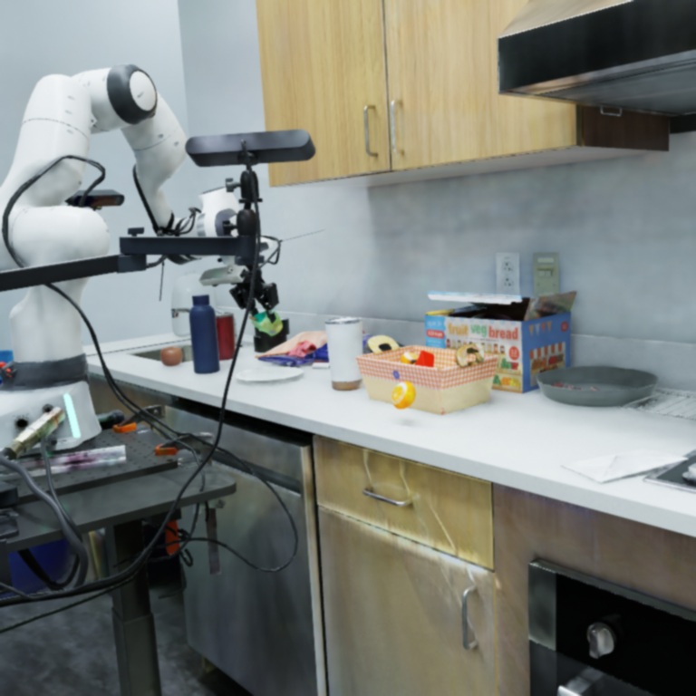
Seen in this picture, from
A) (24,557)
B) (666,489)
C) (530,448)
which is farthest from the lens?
(530,448)

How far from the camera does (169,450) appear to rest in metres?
1.24

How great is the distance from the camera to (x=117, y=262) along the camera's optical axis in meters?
1.02

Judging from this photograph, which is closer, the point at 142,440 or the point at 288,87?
the point at 142,440

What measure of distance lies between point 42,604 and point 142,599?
148.6 centimetres

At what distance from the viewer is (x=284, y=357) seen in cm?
210.2

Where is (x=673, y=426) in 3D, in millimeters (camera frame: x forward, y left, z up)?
(1280, -573, -138)

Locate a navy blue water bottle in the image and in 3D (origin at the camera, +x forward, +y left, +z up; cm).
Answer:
[200, 338], at (199.2, 40.3, 2.6)

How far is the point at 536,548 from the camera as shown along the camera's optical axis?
1.11 meters

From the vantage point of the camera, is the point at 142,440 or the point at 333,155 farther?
the point at 333,155

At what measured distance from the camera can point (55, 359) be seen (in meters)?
1.19

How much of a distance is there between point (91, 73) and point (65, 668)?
1.72 m

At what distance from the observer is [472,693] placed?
126.2 centimetres

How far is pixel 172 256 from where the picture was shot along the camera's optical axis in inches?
64.98

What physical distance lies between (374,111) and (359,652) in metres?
1.15

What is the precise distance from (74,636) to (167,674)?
42.4 cm

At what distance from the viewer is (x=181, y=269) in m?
3.58

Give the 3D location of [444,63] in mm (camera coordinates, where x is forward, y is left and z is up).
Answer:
(1439, -191, 562)

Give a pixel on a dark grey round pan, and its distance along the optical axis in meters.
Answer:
(633, 382), 1.577 meters

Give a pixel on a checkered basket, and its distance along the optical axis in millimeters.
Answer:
(375, 370), 1550 millimeters
